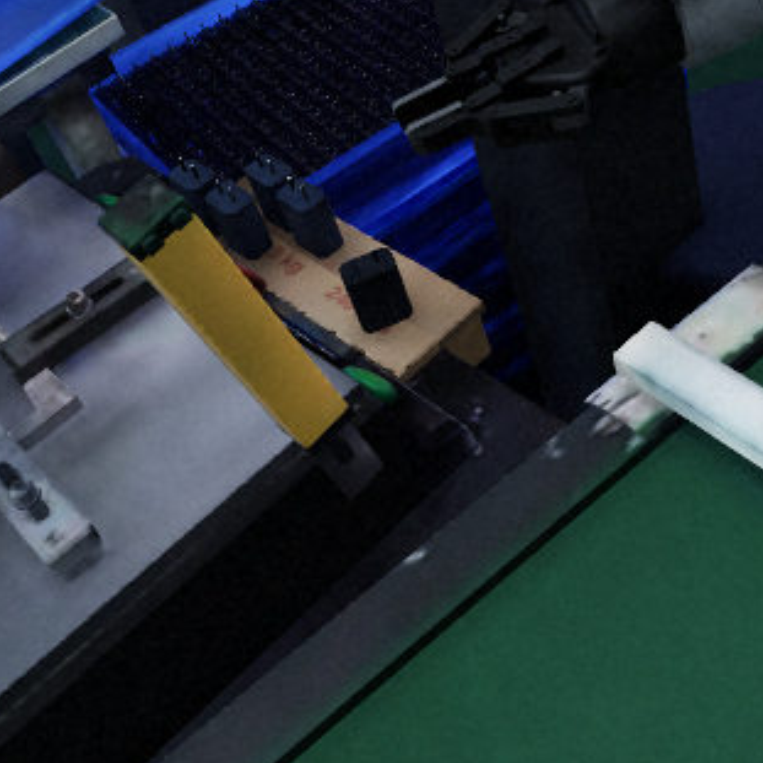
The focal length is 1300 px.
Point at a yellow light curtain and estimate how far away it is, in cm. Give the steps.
Position in the image: (295, 393)
Opposite edges: (221, 362), (274, 314)
Apparent span = sqrt((274 - 221)^2 + (362 - 314)^2) = 72 px
Physical span: about 3.4 cm
Depth = focal length * physical span / apparent span = 1300 * 3.4 / 72 = 61.4 cm
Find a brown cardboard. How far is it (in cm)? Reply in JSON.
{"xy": [433, 315], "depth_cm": 87.1}
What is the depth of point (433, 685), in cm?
62.0
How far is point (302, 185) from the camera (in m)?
0.902
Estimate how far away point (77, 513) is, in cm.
68.0
